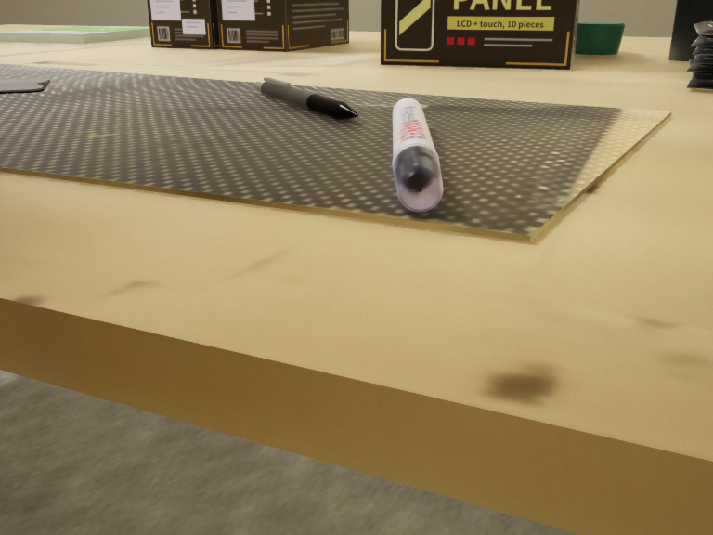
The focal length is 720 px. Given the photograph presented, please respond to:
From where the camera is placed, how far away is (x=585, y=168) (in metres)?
0.275

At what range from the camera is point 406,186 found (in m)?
0.212

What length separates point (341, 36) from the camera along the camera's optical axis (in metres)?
0.950

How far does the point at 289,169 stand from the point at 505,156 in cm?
9.0

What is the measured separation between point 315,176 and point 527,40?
0.443 meters

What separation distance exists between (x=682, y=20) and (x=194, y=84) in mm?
480

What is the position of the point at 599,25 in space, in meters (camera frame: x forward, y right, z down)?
(0.768, 0.260, -0.259)

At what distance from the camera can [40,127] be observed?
362mm

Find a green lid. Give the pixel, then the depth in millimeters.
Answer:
(605, 35), 772 millimeters

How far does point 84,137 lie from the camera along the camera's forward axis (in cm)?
33.9

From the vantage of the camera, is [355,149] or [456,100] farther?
[456,100]

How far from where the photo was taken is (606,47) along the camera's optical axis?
77.9 centimetres

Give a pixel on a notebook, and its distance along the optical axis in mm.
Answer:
(56, 36), 990 mm

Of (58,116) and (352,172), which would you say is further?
(58,116)

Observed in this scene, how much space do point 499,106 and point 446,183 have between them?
0.189 meters

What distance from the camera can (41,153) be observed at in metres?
0.304

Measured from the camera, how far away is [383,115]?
394 millimetres

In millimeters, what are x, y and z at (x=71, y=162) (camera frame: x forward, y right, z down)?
(289, -114, -42)

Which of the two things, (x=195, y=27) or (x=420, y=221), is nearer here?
(x=420, y=221)
